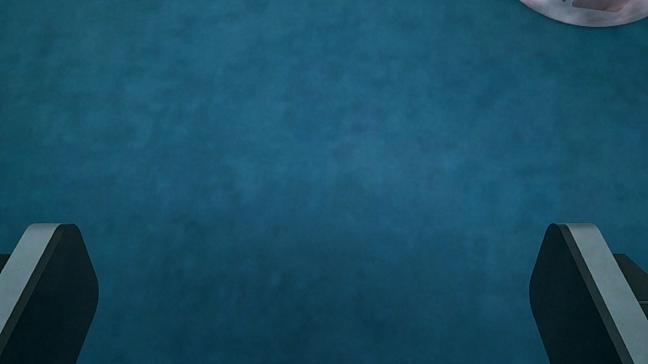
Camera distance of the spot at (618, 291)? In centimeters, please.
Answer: 8.9cm
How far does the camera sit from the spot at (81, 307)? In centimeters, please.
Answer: 10.7cm
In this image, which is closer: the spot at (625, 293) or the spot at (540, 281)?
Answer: The spot at (625, 293)
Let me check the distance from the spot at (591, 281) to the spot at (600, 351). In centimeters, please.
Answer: 1.1cm
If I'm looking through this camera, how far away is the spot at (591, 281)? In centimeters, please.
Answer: 9.1cm
